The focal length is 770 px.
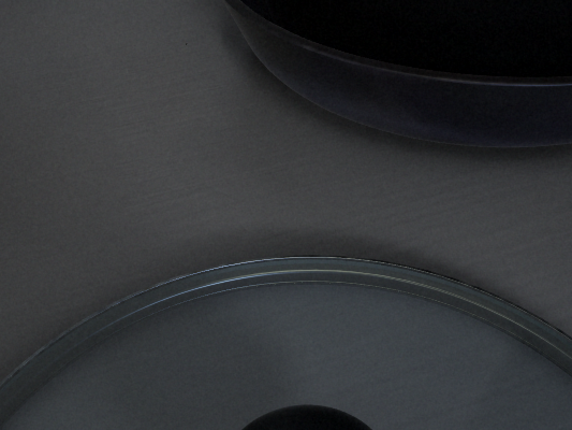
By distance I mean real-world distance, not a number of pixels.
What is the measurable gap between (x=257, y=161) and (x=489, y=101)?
0.117m

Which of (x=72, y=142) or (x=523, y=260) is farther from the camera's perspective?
(x=72, y=142)

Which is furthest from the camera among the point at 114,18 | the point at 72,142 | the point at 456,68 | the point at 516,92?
the point at 114,18

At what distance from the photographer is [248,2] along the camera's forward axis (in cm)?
47.0

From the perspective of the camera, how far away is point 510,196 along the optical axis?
356 mm

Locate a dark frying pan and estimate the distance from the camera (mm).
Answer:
(570,112), 337 mm

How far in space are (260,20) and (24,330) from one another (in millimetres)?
178

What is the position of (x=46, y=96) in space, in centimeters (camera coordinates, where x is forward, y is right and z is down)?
(43.8, -13.5, -6.7)

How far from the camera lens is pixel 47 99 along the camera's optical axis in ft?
1.428

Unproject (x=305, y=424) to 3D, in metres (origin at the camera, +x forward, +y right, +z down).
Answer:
(0.197, 0.005, 0.053)

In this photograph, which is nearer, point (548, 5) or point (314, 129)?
point (548, 5)

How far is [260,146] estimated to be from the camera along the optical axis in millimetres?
393

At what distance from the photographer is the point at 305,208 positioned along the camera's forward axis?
355mm

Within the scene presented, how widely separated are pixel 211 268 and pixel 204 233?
0.038m

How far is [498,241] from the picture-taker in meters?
0.333

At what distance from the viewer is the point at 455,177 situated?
0.368 m

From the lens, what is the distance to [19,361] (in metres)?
0.292

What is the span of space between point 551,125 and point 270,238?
0.136m
